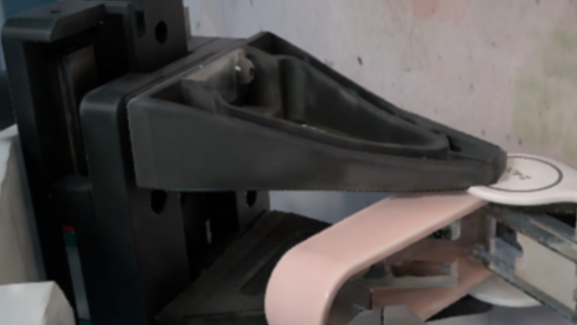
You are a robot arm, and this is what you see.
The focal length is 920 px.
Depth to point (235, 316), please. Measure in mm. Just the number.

210

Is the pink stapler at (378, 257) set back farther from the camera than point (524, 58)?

No.

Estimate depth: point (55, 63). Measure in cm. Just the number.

20.5

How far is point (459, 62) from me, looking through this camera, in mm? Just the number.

236

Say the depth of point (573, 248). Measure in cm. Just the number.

18.1

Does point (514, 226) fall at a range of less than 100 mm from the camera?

No.

